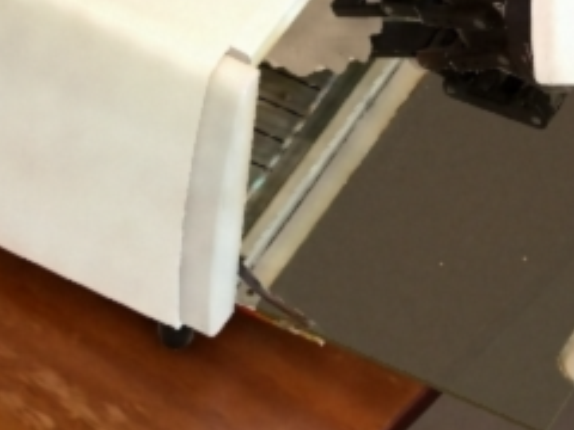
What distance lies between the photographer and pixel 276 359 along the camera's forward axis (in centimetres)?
189.1

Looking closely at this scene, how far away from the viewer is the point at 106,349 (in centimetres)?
188.7

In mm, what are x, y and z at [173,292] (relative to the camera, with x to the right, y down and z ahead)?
(-56, 38, 1841)

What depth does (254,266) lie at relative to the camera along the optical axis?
1.889 metres

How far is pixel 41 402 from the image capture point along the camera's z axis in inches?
73.31

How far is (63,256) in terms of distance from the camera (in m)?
1.867

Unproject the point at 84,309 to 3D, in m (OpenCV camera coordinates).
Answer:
(-0.102, 0.048, 1.903)

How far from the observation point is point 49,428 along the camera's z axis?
1852 millimetres

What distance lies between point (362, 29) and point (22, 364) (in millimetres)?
243

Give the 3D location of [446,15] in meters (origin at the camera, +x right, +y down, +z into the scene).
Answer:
(0.078, -0.098, 1.834)

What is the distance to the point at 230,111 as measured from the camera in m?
1.744

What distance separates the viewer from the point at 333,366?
6.205 ft

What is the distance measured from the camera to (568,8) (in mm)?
1710

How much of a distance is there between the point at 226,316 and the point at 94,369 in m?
0.072
